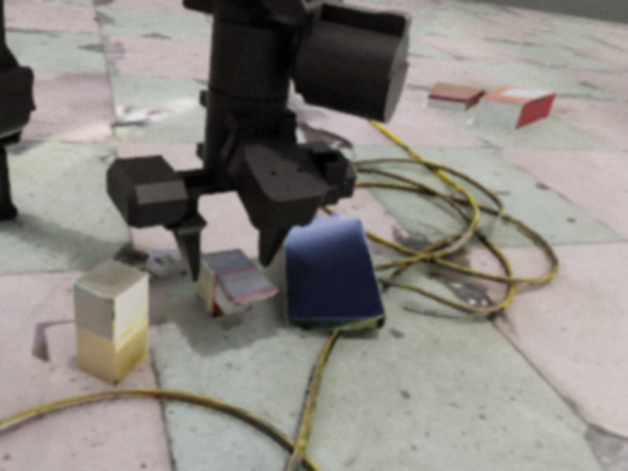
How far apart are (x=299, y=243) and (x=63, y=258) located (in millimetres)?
216

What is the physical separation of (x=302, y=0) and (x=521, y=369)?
33.8 cm

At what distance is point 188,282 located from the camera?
1.702 ft

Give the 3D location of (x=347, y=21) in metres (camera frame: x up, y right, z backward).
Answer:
(0.131, 0.020, -0.360)

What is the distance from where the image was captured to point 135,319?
39.6 cm

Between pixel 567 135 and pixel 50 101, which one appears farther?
pixel 567 135

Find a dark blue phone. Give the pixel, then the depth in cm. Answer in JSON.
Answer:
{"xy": [328, 258], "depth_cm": 54.7}

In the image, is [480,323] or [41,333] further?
[480,323]

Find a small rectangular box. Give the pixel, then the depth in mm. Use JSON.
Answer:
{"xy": [113, 296], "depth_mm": 366}

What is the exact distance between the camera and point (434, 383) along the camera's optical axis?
458mm

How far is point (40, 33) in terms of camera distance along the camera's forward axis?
1178 millimetres

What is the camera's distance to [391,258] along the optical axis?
2.010 feet

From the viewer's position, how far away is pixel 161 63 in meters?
1.12

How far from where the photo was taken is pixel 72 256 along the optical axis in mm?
523

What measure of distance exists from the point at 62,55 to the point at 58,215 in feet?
2.02

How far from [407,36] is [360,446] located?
26.6cm

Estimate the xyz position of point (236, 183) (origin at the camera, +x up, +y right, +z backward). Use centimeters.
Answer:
(3.5, -5.3, -39.6)

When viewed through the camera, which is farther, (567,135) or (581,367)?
(567,135)

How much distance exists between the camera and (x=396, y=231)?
0.67m
